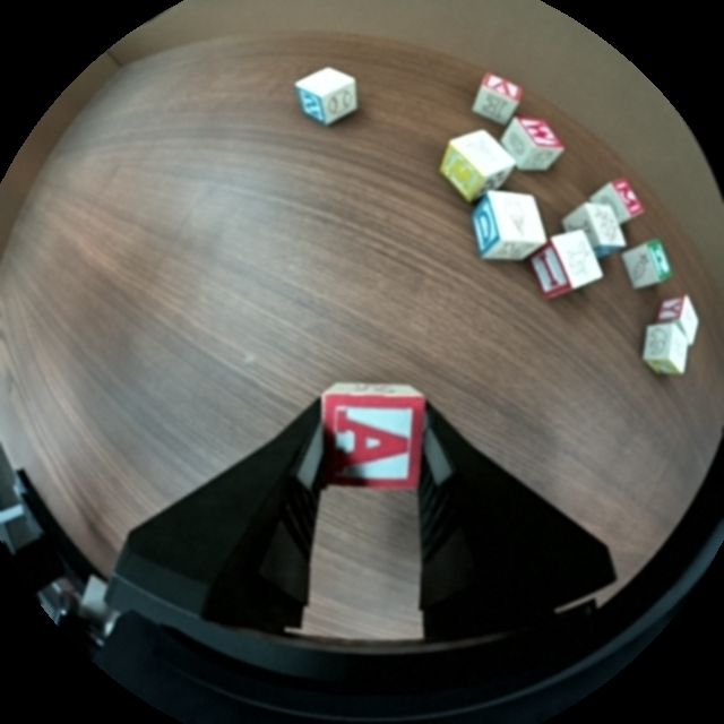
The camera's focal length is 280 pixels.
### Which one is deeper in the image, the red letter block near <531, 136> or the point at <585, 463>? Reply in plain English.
Between the point at <585, 463> and the red letter block near <531, 136>, the greater distance from the camera belongs to the point at <585, 463>.

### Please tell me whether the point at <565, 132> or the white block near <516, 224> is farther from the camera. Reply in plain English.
Of the point at <565, 132> and the white block near <516, 224>, the one farther from the camera is the point at <565, 132>.

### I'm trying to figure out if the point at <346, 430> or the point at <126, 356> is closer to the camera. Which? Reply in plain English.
Of the point at <346, 430> and the point at <126, 356>, nearest the camera position is the point at <346, 430>.

